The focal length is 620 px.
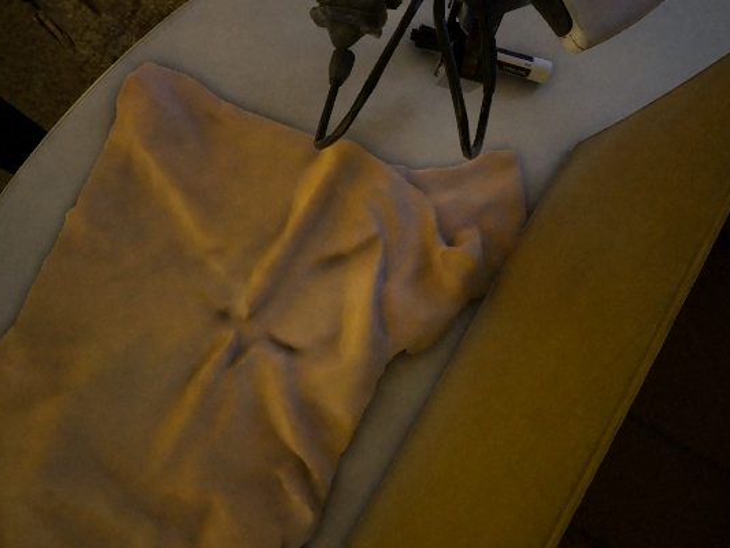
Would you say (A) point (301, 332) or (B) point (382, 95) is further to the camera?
(B) point (382, 95)

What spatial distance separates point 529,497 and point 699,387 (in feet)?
1.08

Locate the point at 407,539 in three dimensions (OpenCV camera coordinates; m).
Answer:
(0.026, 0.160, 0.376)

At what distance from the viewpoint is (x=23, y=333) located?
462 millimetres

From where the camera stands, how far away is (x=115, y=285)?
47.8cm

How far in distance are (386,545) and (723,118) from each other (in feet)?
1.03

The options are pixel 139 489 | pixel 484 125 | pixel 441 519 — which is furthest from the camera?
pixel 139 489

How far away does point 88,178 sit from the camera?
481 mm

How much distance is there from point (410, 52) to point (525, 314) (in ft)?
0.81

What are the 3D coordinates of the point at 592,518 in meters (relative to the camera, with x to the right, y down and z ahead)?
(0.187, 0.201, 0.509)

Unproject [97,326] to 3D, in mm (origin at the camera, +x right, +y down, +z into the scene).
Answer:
(-200, 40, 474)

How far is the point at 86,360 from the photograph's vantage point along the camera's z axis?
0.46m

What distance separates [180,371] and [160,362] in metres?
0.02

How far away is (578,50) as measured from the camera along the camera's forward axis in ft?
1.02

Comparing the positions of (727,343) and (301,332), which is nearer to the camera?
(301,332)

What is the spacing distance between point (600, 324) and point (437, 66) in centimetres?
26.3

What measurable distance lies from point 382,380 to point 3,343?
282mm

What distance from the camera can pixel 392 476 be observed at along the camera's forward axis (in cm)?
47.7

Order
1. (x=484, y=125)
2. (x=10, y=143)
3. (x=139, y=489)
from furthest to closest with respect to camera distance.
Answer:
(x=10, y=143)
(x=139, y=489)
(x=484, y=125)

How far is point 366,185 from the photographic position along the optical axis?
48.4 cm

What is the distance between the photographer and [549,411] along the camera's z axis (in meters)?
0.30

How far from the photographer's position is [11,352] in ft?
1.51

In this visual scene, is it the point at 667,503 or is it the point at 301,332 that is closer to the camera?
the point at 301,332
